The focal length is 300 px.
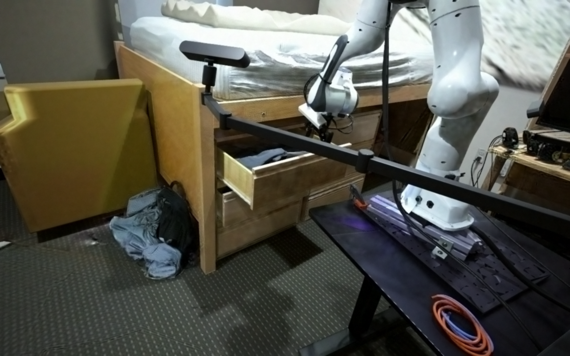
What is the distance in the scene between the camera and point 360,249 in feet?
2.692

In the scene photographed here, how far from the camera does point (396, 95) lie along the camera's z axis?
204.0 centimetres

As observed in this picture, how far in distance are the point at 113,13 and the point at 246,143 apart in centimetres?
156.9

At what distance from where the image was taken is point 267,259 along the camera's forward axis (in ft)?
5.842

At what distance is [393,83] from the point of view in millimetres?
1942

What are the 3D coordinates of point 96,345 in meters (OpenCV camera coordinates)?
(-0.797, 0.706, 1.252)

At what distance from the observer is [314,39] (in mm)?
1555

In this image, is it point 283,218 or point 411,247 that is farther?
point 283,218

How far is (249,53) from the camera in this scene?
1253 mm

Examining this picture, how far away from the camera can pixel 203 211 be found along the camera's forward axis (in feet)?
4.696

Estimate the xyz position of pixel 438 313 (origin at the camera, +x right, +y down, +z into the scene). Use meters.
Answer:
(0.331, 0.291, 0.639)

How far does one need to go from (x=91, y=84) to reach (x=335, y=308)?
1715 mm

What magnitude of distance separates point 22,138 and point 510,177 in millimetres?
2889

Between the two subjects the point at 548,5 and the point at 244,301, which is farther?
the point at 548,5

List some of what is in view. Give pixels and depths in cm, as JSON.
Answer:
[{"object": "grey blue clothes", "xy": [139, 227], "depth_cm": 176.1}, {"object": "blanket", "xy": [219, 16], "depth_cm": 149.0}, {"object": "armchair", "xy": [100, 141], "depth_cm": 165.5}, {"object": "black backpack", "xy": [174, 208], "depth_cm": 163.5}]

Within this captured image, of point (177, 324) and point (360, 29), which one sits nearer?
point (360, 29)

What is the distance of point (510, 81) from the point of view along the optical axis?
2.167m

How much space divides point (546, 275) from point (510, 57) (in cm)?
199.1
